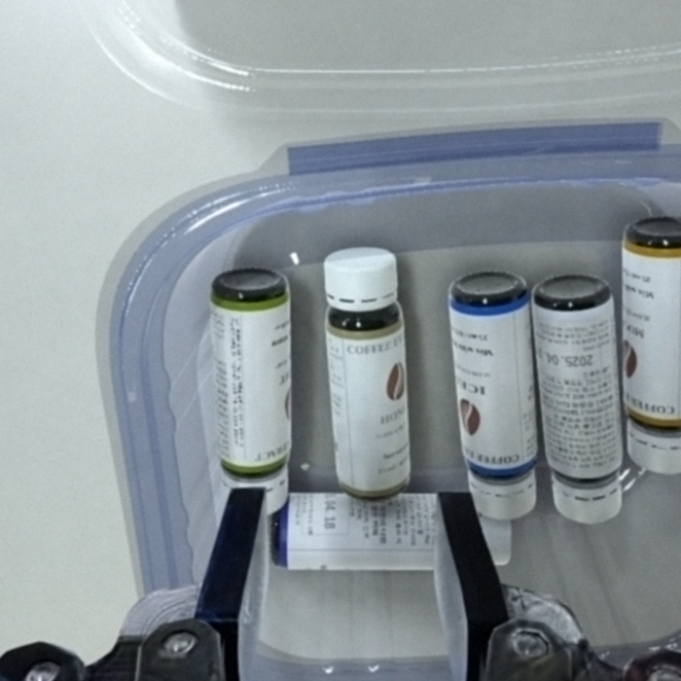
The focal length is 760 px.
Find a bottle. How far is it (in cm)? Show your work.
Pixel: (575, 360)
Endpoints: (570, 274), (586, 522)
Apparent size = √((586 - 570)² + (522 - 274)²) = 249 px
Physical size ≈ 7.9 cm
Depth = focal length · physical size / apparent size = 760 · 7.9 / 249 = 24.1 cm
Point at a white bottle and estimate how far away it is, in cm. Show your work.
Pixel: (370, 383)
Endpoints: (331, 405), (407, 400)
Apparent size = √((407 - 331)² + (405 - 400)²) = 76 px
Physical size ≈ 2.3 cm
Depth = focal length · physical size / apparent size = 760 · 2.3 / 76 = 23.0 cm
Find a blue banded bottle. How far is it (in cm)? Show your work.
Pixel: (507, 492)
Endpoints: (485, 270), (508, 519)
Apparent size = √((508 - 485)² + (519 - 270)²) = 250 px
Physical size ≈ 7.9 cm
Depth = focal length · physical size / apparent size = 760 · 7.9 / 250 = 24.0 cm
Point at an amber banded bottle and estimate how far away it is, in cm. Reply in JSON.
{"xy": [669, 417], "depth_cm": 22.9}
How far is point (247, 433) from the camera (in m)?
0.229
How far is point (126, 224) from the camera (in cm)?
23.7
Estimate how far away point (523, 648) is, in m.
0.110
